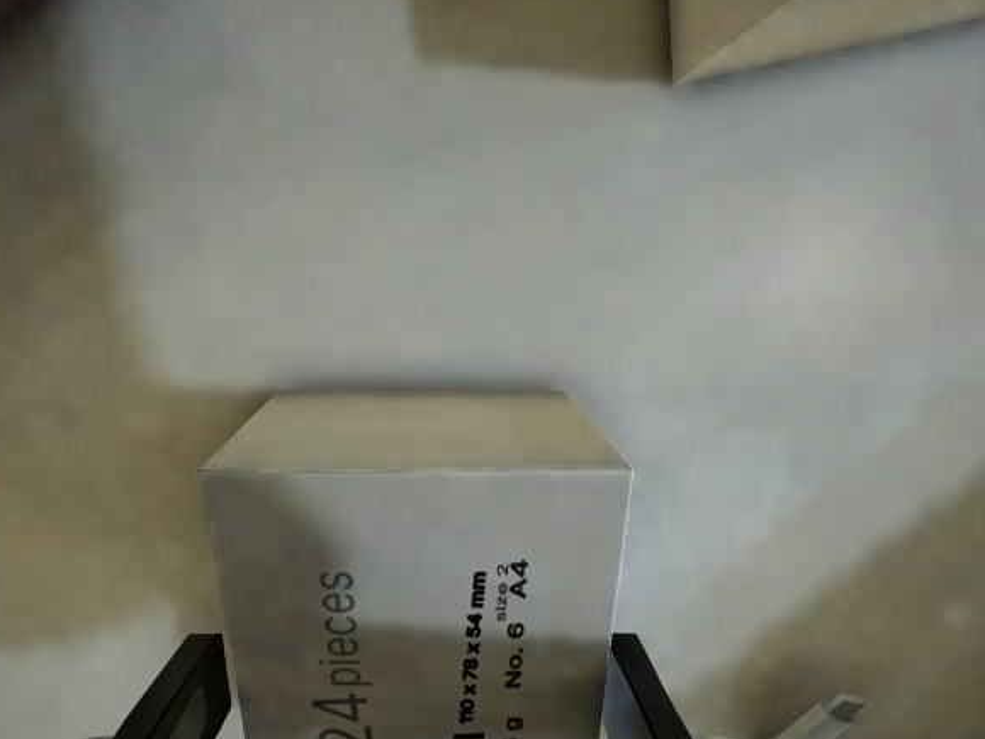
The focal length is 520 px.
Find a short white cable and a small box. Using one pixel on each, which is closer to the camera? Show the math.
Short white cable: pixel (802, 738), depth ≈ 16.4 cm
Small box: pixel (389, 651), depth ≈ 10.5 cm
Compare the depths: 10.5 < 16.4
Answer: small box
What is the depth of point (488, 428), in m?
0.114
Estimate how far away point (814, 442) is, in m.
0.151
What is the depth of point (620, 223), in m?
0.133
